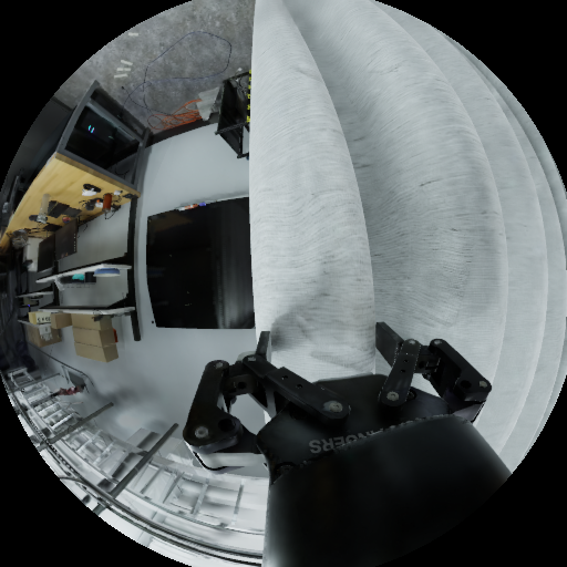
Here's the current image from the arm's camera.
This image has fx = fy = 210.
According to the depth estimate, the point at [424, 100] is 10.7 cm from the camera.
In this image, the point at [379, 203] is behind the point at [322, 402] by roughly 13.4 cm.
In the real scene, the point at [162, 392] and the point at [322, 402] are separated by 193.4 cm, point to point.
